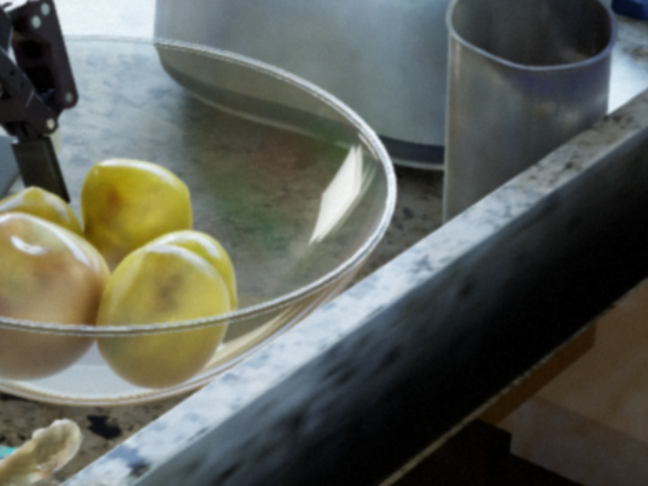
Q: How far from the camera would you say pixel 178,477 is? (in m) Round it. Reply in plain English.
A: The scene depth at pixel 178,477 is 1.1 m.
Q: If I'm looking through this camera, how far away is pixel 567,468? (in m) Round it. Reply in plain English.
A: Pixel 567,468 appears at a camera distance of 2.7 m.
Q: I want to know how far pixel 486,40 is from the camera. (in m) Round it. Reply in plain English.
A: Pixel 486,40 has a depth from the camera of 1.5 m.
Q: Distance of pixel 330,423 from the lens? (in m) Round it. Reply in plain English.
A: In this image, the depth of pixel 330,423 is roughly 1.2 m.
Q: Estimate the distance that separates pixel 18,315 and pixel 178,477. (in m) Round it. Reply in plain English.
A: Measured in 3D, the distance from pixel 18,315 to pixel 178,477 is 0.2 m.
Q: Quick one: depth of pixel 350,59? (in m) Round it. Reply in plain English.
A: The distance from the camera to pixel 350,59 is 1.5 m.
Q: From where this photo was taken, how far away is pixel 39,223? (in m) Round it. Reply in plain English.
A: The distance between the lens and pixel 39,223 is 1.3 m.
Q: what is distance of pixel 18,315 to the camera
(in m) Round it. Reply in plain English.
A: Pixel 18,315 lies at roughly 1.3 m from the camera.
